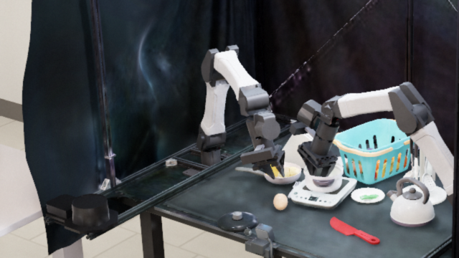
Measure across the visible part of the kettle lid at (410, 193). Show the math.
Real size ≈ 5.6 cm
Edge pixels: (402, 193), (422, 193)
Apparent size = 422 - 402 = 20 px
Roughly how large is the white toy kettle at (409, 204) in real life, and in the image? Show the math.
Real size ≈ 14.2 cm
Edge pixels: (405, 177), (414, 227)
Apparent size = √((414 - 405)² + (227 - 177)²) = 51 px
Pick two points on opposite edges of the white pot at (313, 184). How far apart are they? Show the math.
Real size ≈ 10.9 cm
Edge pixels: (304, 180), (342, 176)
Apparent size = √((342 - 304)² + (180 - 176)²) = 38 px
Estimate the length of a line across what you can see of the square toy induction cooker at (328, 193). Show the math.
Real size ≈ 17.9 cm
Edge pixels: (290, 195), (350, 192)
Apparent size = √((350 - 290)² + (195 - 192)²) = 60 px
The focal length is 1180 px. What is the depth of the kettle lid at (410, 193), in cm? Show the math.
Distance = focal length × real size / apparent size = 1180 × 5.6 / 20 = 330.4 cm
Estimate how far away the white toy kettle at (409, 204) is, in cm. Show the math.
Distance = focal length × real size / apparent size = 1180 × 14.2 / 51 = 328.5 cm
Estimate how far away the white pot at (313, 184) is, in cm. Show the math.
Distance = focal length × real size / apparent size = 1180 × 10.9 / 38 = 338.5 cm
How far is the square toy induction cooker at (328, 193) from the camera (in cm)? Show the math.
Distance = focal length × real size / apparent size = 1180 × 17.9 / 60 = 352.0 cm
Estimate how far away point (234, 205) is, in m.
3.484
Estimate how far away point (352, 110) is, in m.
3.297
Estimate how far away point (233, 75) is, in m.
3.376
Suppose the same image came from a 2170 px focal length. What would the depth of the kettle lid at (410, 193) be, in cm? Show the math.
Distance = focal length × real size / apparent size = 2170 × 5.6 / 20 = 607.6 cm
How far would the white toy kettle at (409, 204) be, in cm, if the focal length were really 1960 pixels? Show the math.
Distance = focal length × real size / apparent size = 1960 × 14.2 / 51 = 545.7 cm
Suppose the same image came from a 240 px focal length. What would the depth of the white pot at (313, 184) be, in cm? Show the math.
Distance = focal length × real size / apparent size = 240 × 10.9 / 38 = 68.8 cm
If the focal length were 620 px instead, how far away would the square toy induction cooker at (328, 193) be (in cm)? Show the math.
Distance = focal length × real size / apparent size = 620 × 17.9 / 60 = 185.0 cm
